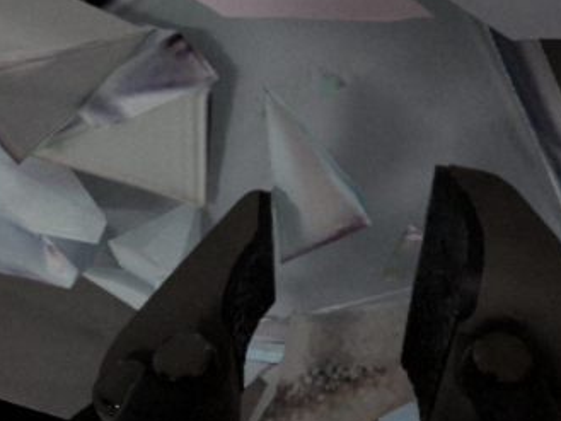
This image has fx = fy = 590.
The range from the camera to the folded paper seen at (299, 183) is 11.8 cm.
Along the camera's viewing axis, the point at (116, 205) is 19.8 cm out.
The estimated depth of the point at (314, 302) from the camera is 22.2 cm.
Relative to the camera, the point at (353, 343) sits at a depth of 14.3 cm.
